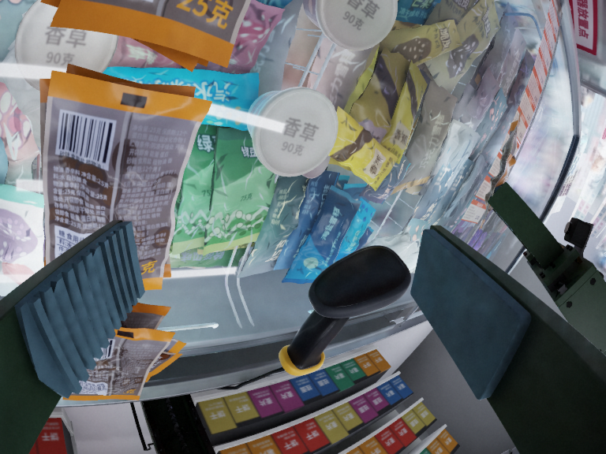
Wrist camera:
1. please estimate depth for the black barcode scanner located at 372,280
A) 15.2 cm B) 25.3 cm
B)
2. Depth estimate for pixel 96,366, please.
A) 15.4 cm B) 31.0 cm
A)
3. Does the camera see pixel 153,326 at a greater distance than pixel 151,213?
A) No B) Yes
B)
